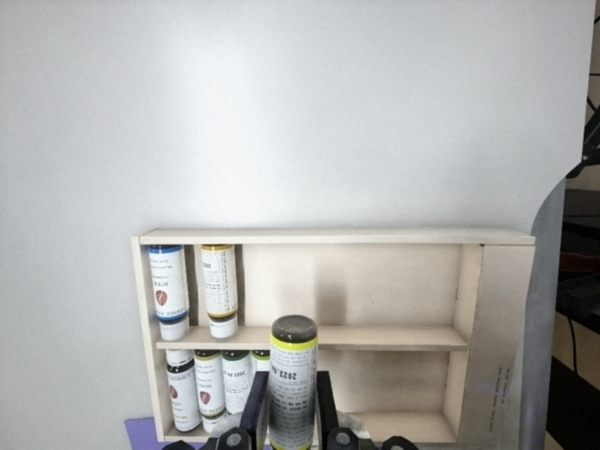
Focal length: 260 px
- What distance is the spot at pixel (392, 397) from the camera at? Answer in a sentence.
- The spot at pixel (392, 397) lies at roughly 23 cm from the camera.
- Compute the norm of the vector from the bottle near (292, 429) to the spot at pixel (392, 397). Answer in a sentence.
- The real-world distance between the bottle near (292, 429) and the spot at pixel (392, 397) is approximately 16 cm.
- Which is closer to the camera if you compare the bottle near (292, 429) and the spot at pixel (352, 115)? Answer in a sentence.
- Between the bottle near (292, 429) and the spot at pixel (352, 115), the one that comes first in depth is the bottle near (292, 429).
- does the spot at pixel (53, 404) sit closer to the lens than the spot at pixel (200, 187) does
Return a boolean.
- false
